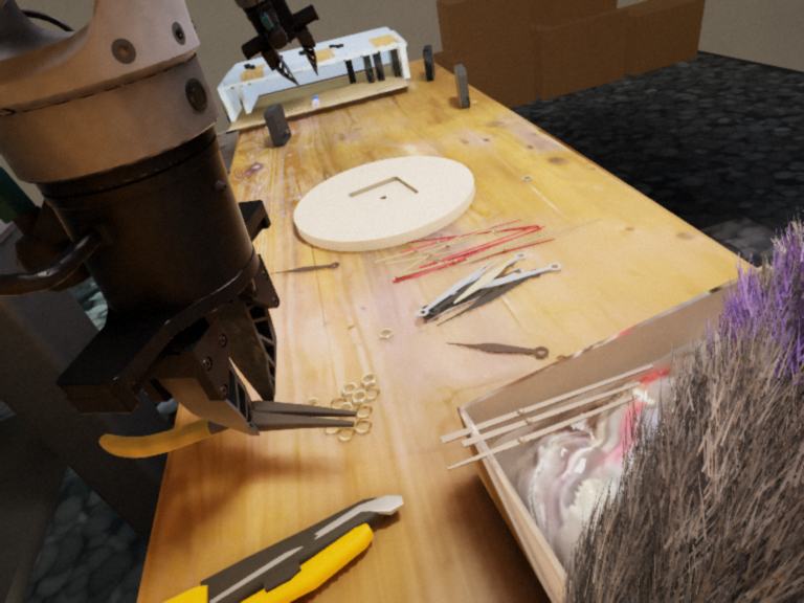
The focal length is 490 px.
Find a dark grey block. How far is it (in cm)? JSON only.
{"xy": [463, 95], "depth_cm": 76.6}
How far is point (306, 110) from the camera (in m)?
0.933
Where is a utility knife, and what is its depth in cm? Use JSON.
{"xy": [335, 536], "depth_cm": 24.2}
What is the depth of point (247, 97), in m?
1.033
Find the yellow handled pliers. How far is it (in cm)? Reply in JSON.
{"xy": [132, 448], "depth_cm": 27.3}
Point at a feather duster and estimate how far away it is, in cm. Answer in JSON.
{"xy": [706, 526], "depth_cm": 13.9}
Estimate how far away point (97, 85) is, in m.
0.149
